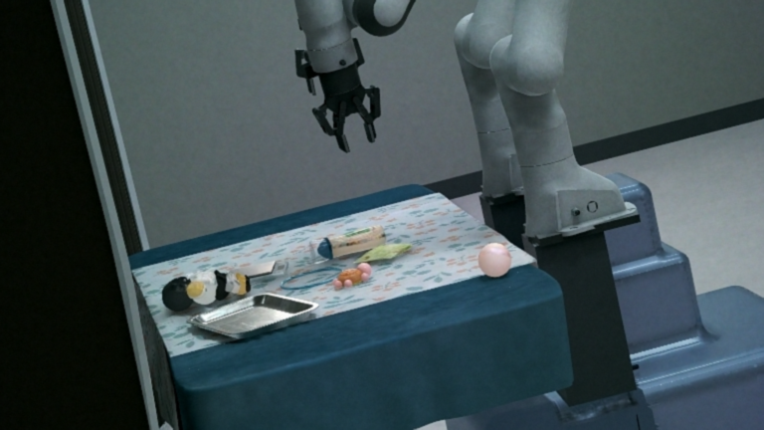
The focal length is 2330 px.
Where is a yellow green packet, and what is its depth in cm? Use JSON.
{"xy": [369, 256], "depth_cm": 473.9}
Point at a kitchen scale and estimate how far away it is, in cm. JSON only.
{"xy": [268, 269], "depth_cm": 481.1}
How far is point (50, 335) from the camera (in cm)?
398.9
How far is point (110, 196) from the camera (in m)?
3.907
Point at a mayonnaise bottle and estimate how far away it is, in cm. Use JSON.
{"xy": [340, 244], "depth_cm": 482.2}
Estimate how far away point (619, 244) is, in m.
4.805
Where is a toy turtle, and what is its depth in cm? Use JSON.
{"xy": [358, 273], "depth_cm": 456.5}
